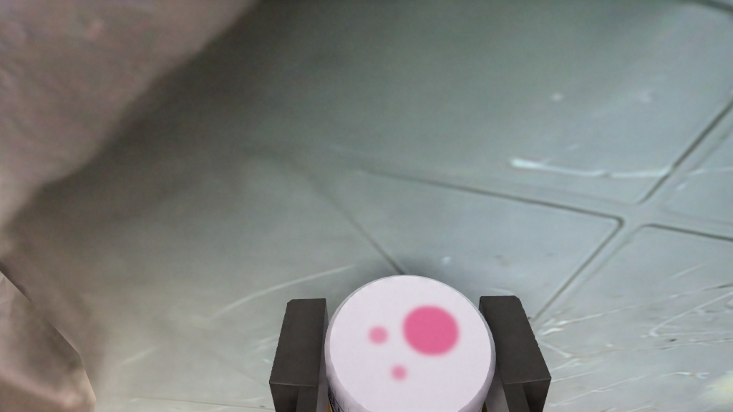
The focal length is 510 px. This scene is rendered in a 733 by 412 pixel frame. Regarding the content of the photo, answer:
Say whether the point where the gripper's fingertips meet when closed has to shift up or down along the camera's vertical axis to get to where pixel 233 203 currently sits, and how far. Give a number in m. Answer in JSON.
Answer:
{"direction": "up", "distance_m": 0.025}

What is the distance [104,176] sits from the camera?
0.299 ft

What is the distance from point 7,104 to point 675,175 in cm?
11.3

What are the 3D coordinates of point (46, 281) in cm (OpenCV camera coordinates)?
(-7.2, 1.7, 11.5)

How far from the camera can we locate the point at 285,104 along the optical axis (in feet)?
0.26

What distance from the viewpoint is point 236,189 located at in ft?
0.31

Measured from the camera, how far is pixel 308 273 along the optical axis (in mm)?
113

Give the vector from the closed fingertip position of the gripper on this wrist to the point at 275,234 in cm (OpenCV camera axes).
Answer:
(-2.6, -1.9, 0.3)

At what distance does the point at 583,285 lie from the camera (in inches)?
4.56

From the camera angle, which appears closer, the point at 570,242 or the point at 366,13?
the point at 366,13

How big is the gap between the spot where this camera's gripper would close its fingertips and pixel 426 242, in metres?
0.02

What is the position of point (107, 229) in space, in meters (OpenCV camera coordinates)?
(-0.052, 0.005, 0.102)

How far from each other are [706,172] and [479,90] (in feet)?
0.15

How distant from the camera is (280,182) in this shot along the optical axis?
0.09 meters

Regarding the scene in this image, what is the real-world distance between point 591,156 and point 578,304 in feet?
0.16

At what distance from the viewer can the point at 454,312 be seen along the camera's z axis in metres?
0.09

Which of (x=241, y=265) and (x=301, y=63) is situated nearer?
(x=301, y=63)

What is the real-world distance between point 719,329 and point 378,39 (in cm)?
11.9

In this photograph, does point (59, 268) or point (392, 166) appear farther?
point (59, 268)

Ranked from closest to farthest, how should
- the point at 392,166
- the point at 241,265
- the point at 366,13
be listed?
the point at 366,13, the point at 392,166, the point at 241,265

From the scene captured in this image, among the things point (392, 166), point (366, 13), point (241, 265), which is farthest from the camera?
point (241, 265)

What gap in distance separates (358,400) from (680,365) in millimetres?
114

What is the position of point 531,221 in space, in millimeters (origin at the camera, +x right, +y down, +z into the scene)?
(32, 3, 100)

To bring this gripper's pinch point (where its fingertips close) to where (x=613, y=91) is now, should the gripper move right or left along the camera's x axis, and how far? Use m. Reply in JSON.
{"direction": "right", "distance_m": 0.031}

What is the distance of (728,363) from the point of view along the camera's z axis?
14.3 centimetres

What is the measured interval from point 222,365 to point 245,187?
0.07 m

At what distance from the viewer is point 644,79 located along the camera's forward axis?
3.02 inches
